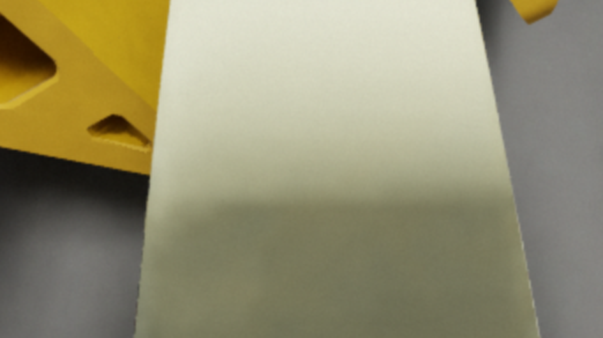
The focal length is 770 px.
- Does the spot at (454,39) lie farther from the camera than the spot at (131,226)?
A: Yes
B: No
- B
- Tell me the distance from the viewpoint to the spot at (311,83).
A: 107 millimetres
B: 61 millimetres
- B
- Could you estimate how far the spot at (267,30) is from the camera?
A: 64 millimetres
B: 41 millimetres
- A
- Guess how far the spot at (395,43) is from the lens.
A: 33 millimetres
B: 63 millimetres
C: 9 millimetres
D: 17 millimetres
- B
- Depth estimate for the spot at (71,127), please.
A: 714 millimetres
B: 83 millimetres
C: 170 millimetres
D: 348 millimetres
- B
